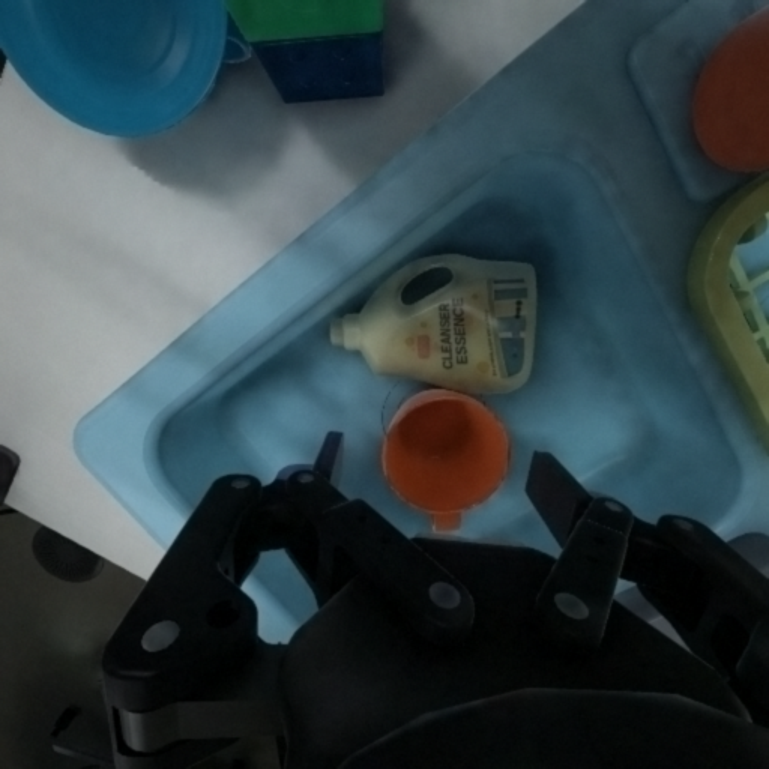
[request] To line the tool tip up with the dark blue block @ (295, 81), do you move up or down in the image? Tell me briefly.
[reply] Needs to go up.
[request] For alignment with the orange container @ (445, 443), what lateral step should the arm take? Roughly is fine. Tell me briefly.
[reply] 0.01 m to the right.
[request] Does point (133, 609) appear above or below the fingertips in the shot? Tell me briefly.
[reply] Point (133, 609) appears below the fingertips in the shot.
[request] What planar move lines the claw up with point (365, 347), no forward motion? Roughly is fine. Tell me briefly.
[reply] 0.03 m to the left and 0.05 m up, roughly.
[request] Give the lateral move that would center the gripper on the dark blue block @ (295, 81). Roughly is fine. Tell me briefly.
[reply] Should be 0.07 m to the left.
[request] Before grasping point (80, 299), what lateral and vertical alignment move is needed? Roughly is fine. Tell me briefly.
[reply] Shift it 0.22 m to the left and 0.06 m up.
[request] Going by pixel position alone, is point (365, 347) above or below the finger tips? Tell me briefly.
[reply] Point (365, 347) appears above the finger tips in the camera image.
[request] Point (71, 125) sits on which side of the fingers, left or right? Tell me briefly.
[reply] Left for point (71, 125).
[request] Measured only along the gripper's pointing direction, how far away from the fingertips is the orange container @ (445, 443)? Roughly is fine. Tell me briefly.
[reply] Roughly 0.03 m ahead of the tips.
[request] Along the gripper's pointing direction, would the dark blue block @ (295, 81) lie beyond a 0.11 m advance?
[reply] No
